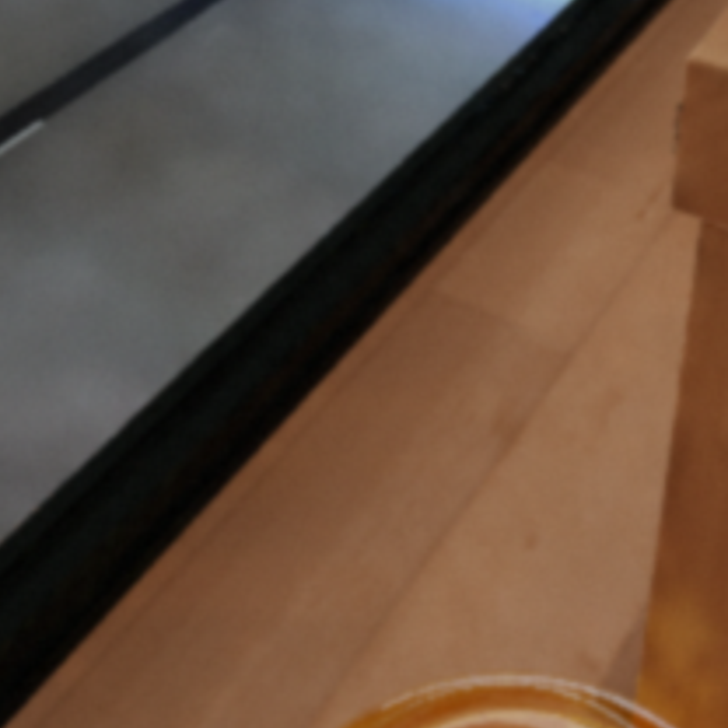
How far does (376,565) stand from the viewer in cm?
25.4

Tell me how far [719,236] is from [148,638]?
0.603 feet

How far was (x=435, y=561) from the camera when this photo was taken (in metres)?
0.253

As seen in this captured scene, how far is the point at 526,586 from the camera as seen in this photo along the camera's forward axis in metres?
0.246

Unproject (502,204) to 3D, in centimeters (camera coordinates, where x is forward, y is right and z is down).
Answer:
(33.3, 4.2, -4.9)

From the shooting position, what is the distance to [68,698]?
9.57 inches

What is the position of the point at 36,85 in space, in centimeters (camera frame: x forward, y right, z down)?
(178.2, -50.6, -44.1)

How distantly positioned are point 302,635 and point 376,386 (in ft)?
0.225

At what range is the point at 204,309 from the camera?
1.403 meters

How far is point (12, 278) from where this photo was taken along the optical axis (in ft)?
4.847

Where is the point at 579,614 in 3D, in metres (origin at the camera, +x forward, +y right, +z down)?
(0.240, 0.047, 0.053)

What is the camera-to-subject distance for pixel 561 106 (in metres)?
0.353

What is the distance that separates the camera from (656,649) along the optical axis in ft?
0.496

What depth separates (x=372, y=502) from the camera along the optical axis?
0.871ft
